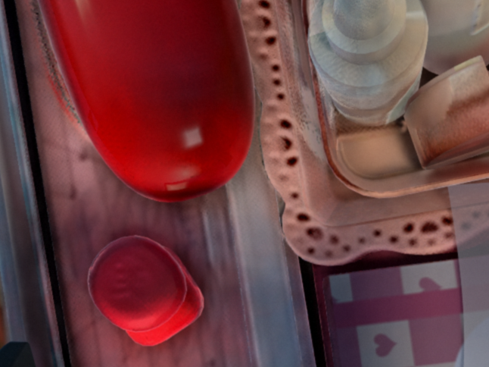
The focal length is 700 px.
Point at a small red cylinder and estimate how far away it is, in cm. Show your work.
Pixel: (147, 271)
Edges: (111, 242), (173, 335)
Size in pixels = √((173 - 111)² + (335 - 242)²) = 112 px
Real size ≈ 4.2 cm
Depth = focal length · real size / size in pixels = 700 · 4.2 / 112 = 26.2 cm
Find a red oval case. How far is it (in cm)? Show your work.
Pixel: (179, 73)
Edges: (71, 99), (247, 45)
Size in pixels = √((247 - 71)² + (99 - 45)²) = 184 px
Real size ≈ 6.5 cm
Depth = focal length · real size / size in pixels = 700 · 6.5 / 184 = 24.7 cm
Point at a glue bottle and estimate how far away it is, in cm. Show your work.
Pixel: (377, 80)
Edges: (312, 59), (426, 44)
Size in pixels = √((426 - 312)² + (59 - 44)²) = 115 px
Real size ≈ 3.4 cm
Depth = focal length · real size / size in pixels = 700 · 3.4 / 115 = 20.7 cm
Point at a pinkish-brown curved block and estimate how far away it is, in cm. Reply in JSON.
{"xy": [446, 123], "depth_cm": 22.9}
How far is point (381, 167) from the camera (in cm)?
27.8
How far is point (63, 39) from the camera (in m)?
0.247
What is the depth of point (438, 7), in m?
0.211
